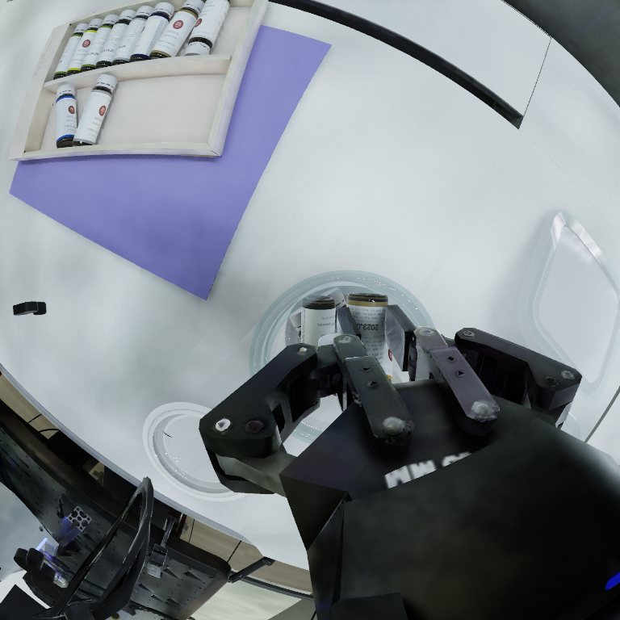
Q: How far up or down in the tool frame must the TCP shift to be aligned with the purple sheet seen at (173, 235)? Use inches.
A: 1.6 inches up
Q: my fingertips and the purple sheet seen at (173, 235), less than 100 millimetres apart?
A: no
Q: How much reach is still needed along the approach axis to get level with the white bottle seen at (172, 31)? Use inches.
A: 4.2 inches
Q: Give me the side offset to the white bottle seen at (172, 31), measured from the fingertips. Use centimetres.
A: 15.6 centimetres to the left
